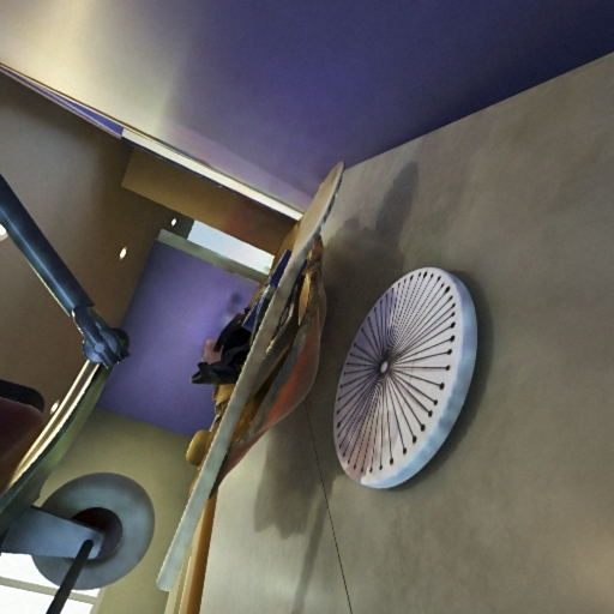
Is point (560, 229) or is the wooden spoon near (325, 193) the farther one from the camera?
wooden spoon near (325, 193)
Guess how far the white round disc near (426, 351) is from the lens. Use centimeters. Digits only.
14.8
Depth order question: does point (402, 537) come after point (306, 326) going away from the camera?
nope
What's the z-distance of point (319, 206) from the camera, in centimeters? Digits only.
29.8
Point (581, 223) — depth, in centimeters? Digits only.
11.4
